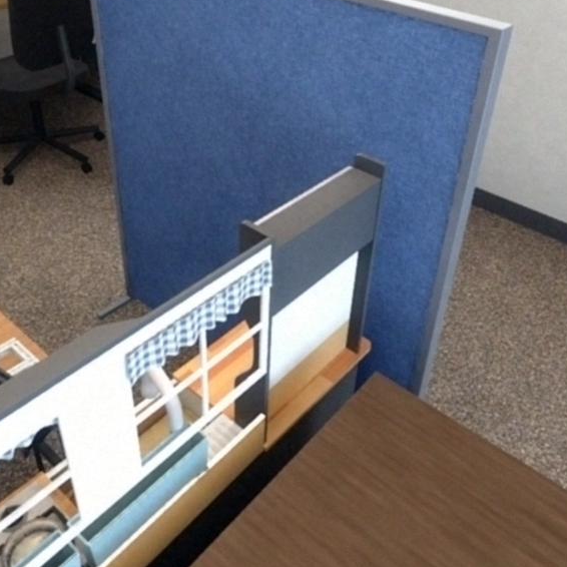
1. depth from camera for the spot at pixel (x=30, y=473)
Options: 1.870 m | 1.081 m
1.870 m
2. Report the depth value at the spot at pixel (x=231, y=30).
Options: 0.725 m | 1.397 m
1.397 m
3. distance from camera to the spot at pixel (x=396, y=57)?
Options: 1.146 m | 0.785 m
1.146 m
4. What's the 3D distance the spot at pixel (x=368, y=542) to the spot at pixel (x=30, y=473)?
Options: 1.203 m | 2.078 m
1.203 m
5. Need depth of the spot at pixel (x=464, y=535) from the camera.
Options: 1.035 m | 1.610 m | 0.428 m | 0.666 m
1.035 m
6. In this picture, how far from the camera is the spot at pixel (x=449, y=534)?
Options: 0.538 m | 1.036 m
1.036 m
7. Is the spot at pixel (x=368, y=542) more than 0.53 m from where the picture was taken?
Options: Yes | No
Yes
